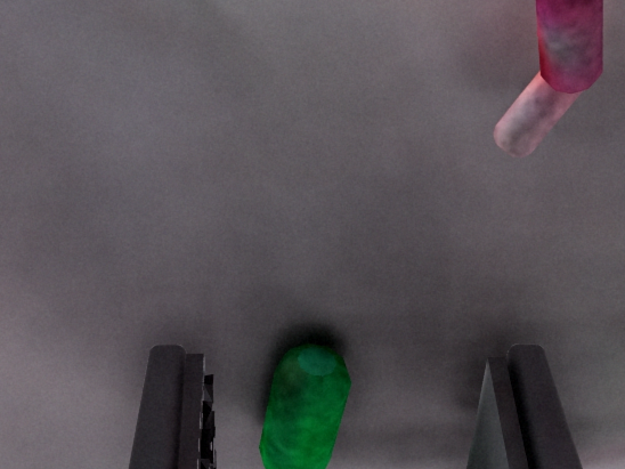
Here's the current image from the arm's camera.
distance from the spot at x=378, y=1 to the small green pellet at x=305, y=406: 2.0 inches.
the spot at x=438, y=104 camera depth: 4.6 inches.
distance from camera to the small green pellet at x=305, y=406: 5.3 inches.
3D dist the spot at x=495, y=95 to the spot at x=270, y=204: 1.1 inches.
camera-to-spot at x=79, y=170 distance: 4.8 inches.
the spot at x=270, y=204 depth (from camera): 4.9 inches.
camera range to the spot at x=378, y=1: 4.3 inches.
